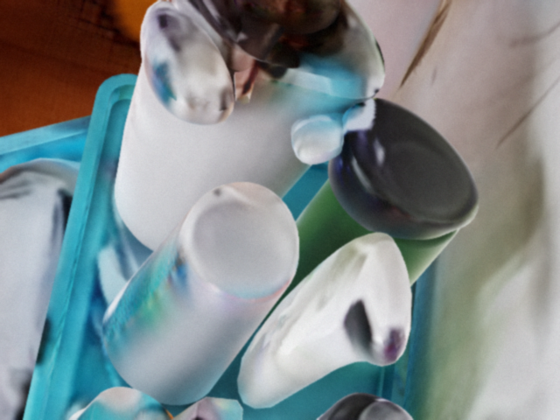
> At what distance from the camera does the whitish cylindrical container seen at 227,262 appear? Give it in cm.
83.7 centimeters
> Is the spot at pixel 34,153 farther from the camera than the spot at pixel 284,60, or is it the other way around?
The spot at pixel 34,153
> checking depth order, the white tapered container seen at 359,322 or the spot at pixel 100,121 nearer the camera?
The white tapered container seen at 359,322
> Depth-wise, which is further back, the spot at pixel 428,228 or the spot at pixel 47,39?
The spot at pixel 47,39
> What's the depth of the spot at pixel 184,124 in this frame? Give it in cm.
89.5 centimeters
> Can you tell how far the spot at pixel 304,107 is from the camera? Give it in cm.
87.6 centimeters
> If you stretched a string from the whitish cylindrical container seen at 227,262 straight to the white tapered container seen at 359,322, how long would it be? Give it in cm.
7.4 centimeters
